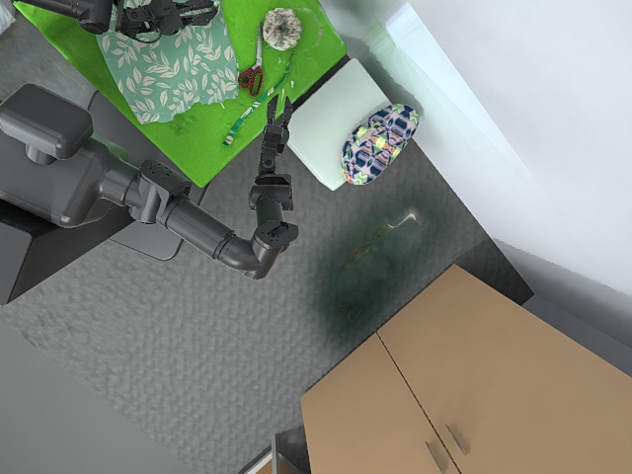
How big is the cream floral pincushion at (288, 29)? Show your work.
Real size ≈ 12.9 cm
Opposite edges: (262, 29), (303, 29)
Size in pixels = 303 − 262 = 41 px
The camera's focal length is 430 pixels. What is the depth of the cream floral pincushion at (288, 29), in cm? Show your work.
Distance = focal length × real size / size in pixels = 430 × 12.9 / 41 = 135.3 cm
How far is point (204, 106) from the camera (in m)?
1.425
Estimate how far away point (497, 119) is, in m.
1.377
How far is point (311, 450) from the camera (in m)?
2.062
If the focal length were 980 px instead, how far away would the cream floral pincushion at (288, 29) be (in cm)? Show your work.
Distance = focal length × real size / size in pixels = 980 × 12.9 / 41 = 308.3 cm
